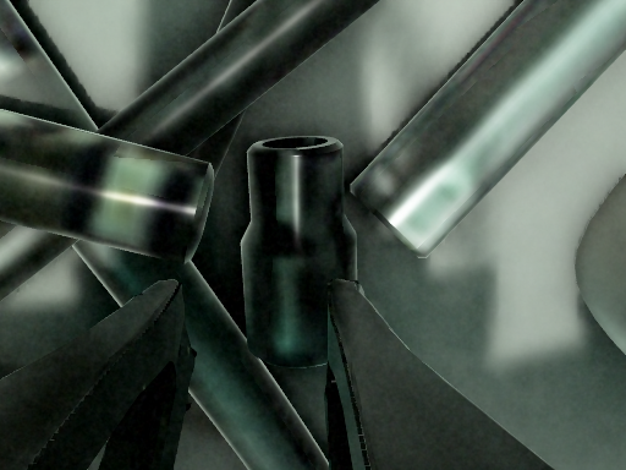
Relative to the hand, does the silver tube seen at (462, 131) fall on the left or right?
I'd say right.
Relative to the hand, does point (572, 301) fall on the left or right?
I'd say right.
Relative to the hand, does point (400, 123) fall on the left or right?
I'd say right.
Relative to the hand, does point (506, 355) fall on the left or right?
I'd say right.
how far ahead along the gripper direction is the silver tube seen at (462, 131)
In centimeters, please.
Around 2.0 centimeters to go.
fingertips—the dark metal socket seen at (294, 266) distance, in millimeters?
It measures 10 millimeters.
